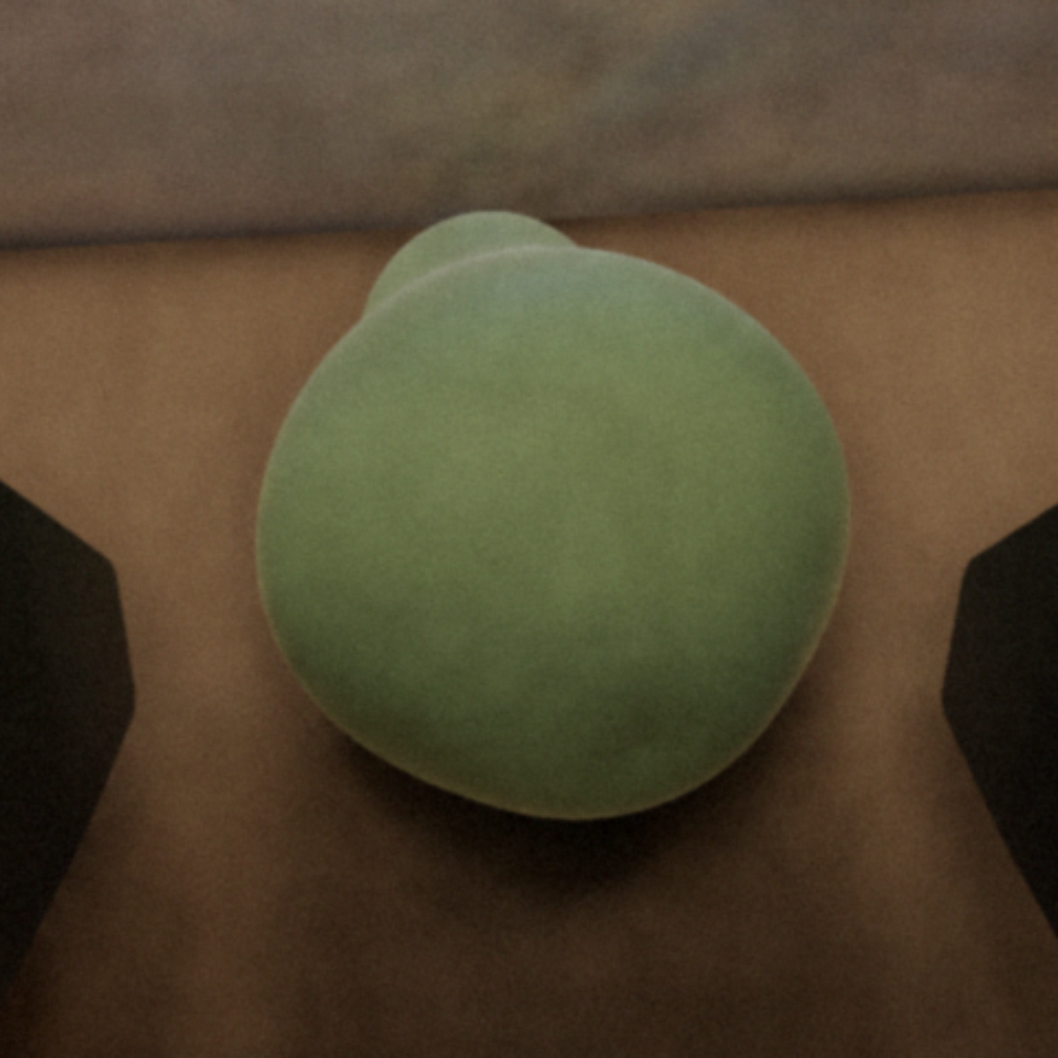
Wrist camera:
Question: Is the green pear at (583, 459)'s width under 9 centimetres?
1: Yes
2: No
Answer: 1: Yes

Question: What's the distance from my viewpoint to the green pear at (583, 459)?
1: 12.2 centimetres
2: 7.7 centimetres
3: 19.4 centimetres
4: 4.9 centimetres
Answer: 2: 7.7 centimetres

